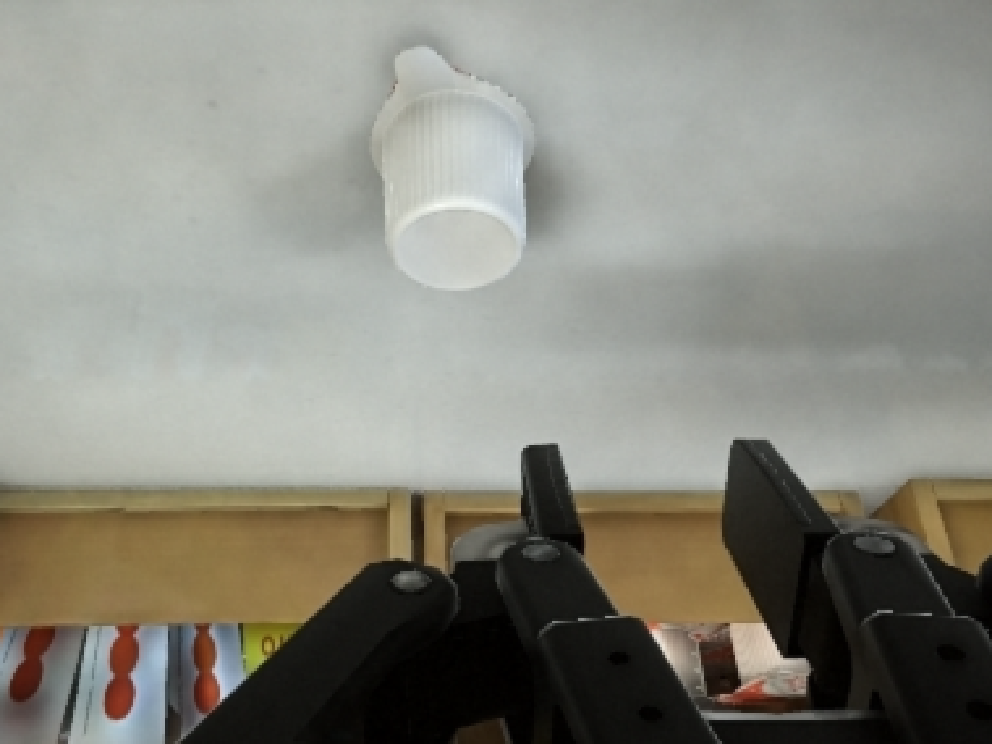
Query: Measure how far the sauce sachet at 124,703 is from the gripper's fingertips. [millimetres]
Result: That's about 217 millimetres.
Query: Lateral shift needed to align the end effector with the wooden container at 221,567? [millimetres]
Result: My estimate is 117 millimetres left.
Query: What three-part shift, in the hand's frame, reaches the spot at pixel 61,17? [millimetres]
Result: Looks like 106 millimetres left, 79 millimetres up and 32 millimetres forward.
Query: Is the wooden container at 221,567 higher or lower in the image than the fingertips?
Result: The wooden container at 221,567 is lower in the image.
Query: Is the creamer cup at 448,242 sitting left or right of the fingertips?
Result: Left.
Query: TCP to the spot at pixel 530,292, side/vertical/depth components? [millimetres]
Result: 15 millimetres left, 15 millimetres up and 86 millimetres forward to get there.
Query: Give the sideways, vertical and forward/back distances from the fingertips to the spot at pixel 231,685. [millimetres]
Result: Travel 113 millimetres left, 133 millimetres down and 113 millimetres forward.
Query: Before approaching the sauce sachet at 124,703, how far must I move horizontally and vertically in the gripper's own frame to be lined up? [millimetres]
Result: Aligning the claw with the sauce sachet at 124,703 in gripper coordinates takes 145 millimetres left and 129 millimetres down.
